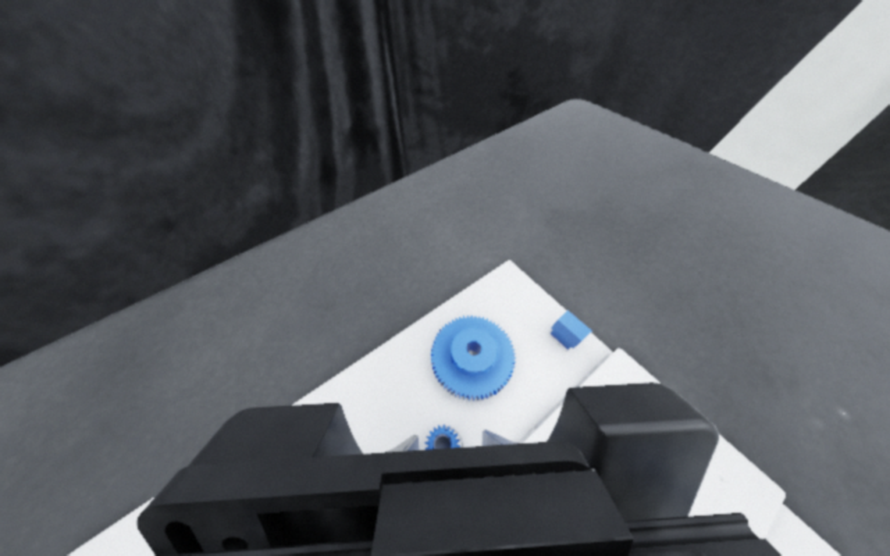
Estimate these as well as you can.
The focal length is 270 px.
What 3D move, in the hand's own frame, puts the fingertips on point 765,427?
21.8 cm to the right, 2.8 cm down and 2.4 cm forward
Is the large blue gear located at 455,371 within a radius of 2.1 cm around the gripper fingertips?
Nope
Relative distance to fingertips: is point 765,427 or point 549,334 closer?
point 549,334
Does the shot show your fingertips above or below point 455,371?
Below
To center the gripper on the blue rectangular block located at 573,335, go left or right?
right
